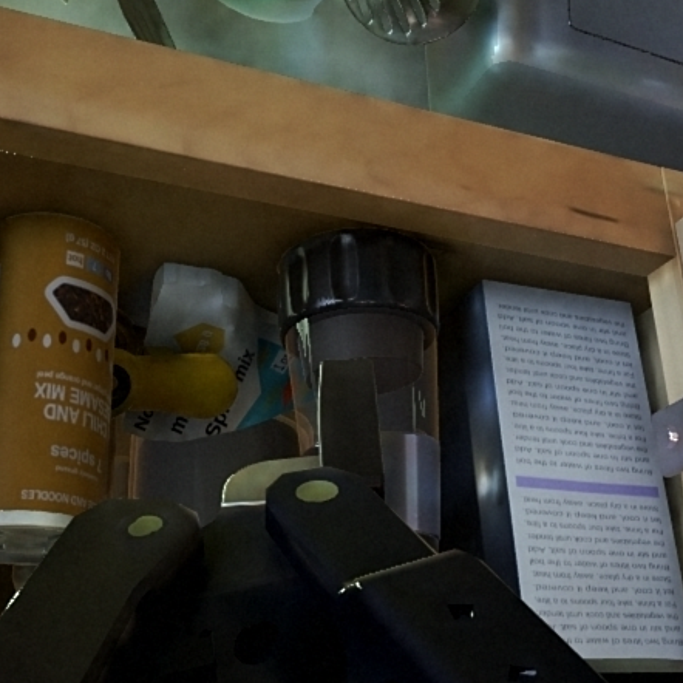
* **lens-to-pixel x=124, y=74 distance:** 35.1 cm
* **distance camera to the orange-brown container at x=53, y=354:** 35.9 cm
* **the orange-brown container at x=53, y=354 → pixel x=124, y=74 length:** 9.3 cm
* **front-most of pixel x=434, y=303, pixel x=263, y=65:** Pixel x=434, y=303
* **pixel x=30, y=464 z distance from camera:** 34.2 cm
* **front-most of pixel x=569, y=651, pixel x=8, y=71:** Pixel x=569, y=651
